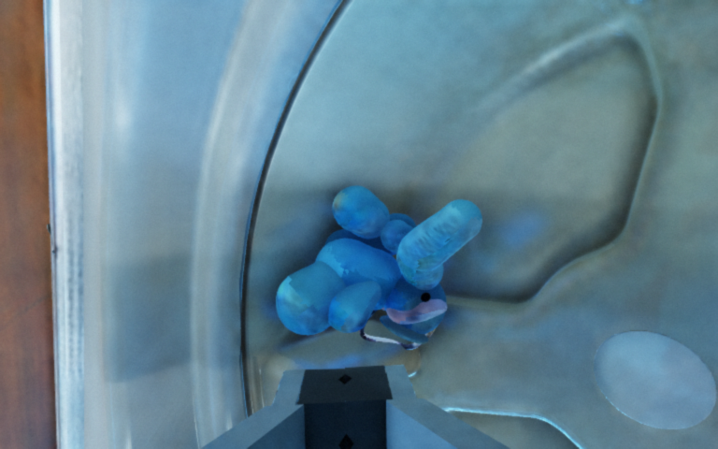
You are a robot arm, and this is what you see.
viewer distance to the blue plush toy at (366, 249) ... 0.140 m.
the surface at (149, 166) depth from viewpoint ... 0.108 m.
the surface at (41, 403) z-depth ... 0.191 m.
depth to the surface at (640, 210) ... 0.103 m.
3D dist the surface at (41, 403) to the blue plush toy at (366, 249) ... 0.207 m.
distance between the surface at (671, 268) and the surface at (105, 67) ... 0.168 m.
depth of the surface at (716, 234) ... 0.092 m.
camera depth of the surface at (105, 67) ... 0.094 m.
